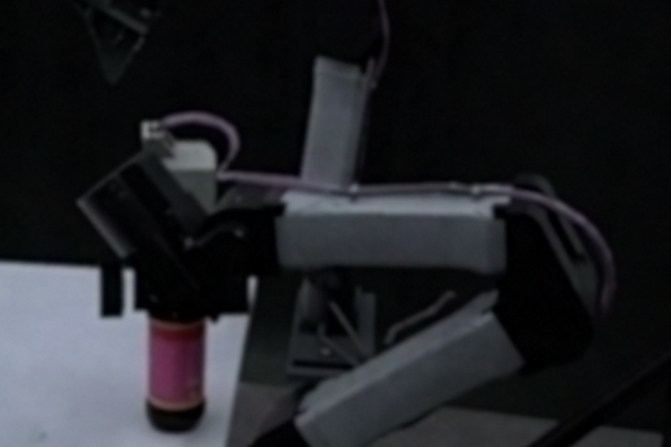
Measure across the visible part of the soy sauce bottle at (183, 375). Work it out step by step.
Real size ≈ 5.9 cm
Edge pixels: (147, 375), (204, 375)
Size in pixels = 204 − 147 = 57 px
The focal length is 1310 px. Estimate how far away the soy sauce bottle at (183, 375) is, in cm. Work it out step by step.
Distance = focal length × real size ÷ size in pixels = 1310 × 5.9 ÷ 57 = 135.6 cm
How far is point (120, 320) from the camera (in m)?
1.608
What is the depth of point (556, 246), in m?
0.969
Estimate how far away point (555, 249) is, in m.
0.962
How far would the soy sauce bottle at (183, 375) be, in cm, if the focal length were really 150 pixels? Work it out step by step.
Distance = focal length × real size ÷ size in pixels = 150 × 5.9 ÷ 57 = 15.5 cm
